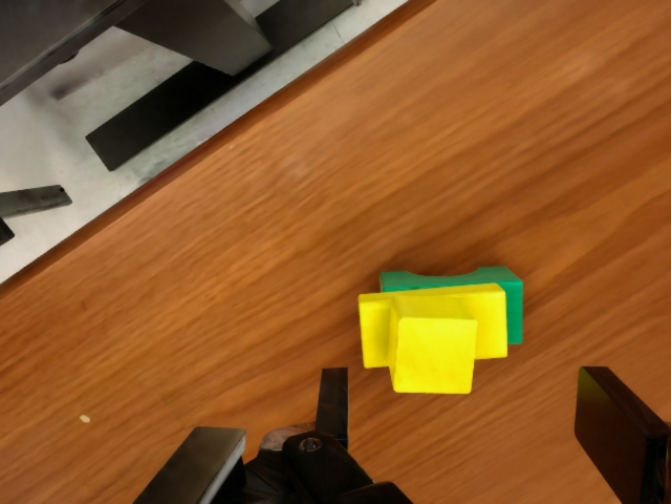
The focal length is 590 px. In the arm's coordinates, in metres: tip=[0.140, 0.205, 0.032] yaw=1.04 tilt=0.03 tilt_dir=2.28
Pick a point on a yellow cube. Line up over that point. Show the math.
Yellow cube: pixel (427, 353)
Where the gripper would land: (434, 335)
Offset right in the picture: about -0.003 m
Offset up in the picture: about -0.007 m
Picture right, in the arm's axes = (cos(yaw), sin(yaw)) = (cos(1.04), sin(1.04)) = (0.506, 0.862)
Picture up, in the arm's axes = (-sin(yaw), cos(yaw)) = (-0.862, 0.506)
Move = offset right * picture right + offset up * picture up = -0.003 * (0.506, 0.862) + (-0.007) * (-0.862, 0.506) = (0.005, -0.006) m
New position = tip + move = (0.140, 0.205) + (0.005, -0.006) = (0.145, 0.199) m
Distance to move = sqrt(0.005^2 + (-0.006)^2) = 0.008 m
Lined up to begin with (within 0.02 m)? 0.008 < 0.02, so yes
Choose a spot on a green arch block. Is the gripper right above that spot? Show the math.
Green arch block: pixel (482, 275)
Where the gripper would land: (434, 335)
Offset right in the picture: about 0.029 m
Offset up in the picture: about 0.008 m
Picture right, in the arm's axes = (cos(yaw), sin(yaw)) = (cos(1.04), sin(1.04)) = (0.506, 0.862)
Picture up, in the arm's axes = (-sin(yaw), cos(yaw)) = (-0.862, 0.506)
Move = offset right * picture right + offset up * picture up = 0.029 * (0.506, 0.862) + 0.008 * (-0.862, 0.506) = (0.008, 0.029) m
New position = tip + move = (0.140, 0.205) + (0.008, 0.029) = (0.148, 0.234) m
Distance to move = sqrt(0.008^2 + 0.029^2) = 0.030 m
Lined up (within 0.02 m)? 0.030 >= 0.02, so no
